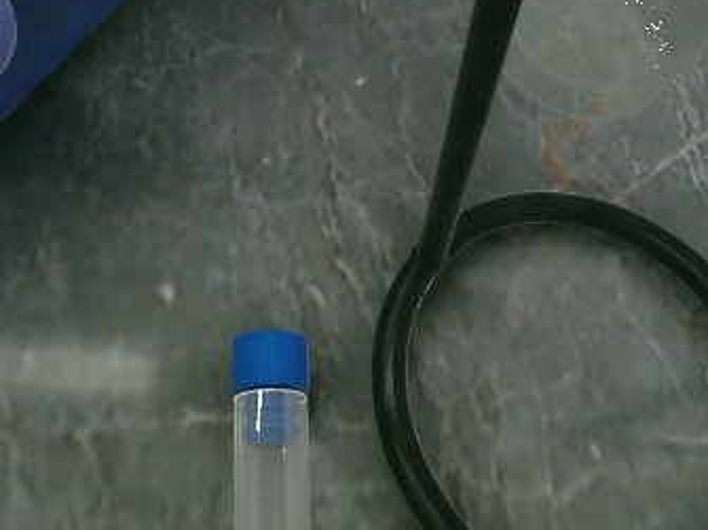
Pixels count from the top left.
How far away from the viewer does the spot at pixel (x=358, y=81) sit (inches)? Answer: 6.8 in
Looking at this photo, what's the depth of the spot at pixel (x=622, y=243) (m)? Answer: 0.174 m
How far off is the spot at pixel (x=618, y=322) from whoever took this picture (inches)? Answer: 6.5 in
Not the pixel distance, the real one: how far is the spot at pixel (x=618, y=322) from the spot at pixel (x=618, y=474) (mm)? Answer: 30 mm
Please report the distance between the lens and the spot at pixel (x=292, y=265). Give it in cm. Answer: 15.2 cm
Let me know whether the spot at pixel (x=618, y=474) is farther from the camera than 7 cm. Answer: Yes
